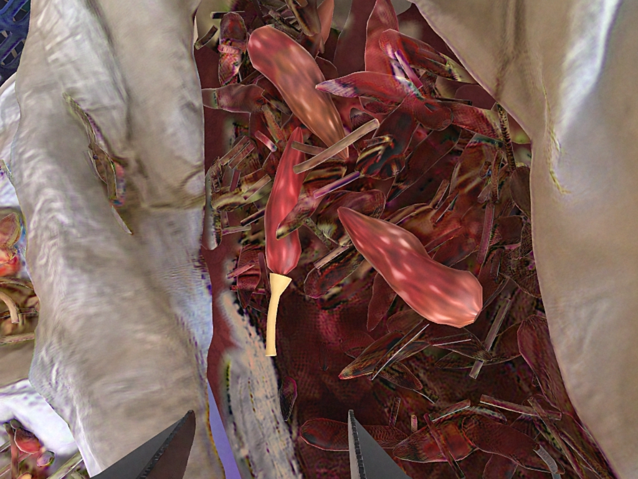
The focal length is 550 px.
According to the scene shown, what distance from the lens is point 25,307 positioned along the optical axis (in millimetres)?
282

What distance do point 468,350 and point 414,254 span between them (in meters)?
0.058

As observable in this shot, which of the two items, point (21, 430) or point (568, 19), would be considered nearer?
point (568, 19)

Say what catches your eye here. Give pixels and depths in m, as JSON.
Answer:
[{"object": "thin dried red chili", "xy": [290, 249], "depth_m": 0.246}]

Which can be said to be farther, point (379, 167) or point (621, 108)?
point (379, 167)

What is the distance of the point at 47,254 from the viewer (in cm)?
22.4

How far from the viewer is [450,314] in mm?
213

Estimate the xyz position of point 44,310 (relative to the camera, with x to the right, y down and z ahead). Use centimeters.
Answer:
(-11.0, 2.9, 21.9)

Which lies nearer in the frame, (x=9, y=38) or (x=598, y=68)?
(x=598, y=68)

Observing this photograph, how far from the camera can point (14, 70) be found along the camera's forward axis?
49.2 cm

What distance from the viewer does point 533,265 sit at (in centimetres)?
22.6

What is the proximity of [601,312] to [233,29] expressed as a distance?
0.216 metres

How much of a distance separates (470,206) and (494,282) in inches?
1.46

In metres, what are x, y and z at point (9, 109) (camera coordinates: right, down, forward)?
(-0.170, -0.071, 0.301)

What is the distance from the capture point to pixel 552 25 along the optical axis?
0.545 feet

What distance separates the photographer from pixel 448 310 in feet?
0.698

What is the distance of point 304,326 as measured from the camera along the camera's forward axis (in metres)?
0.297

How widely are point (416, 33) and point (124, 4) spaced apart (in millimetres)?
156
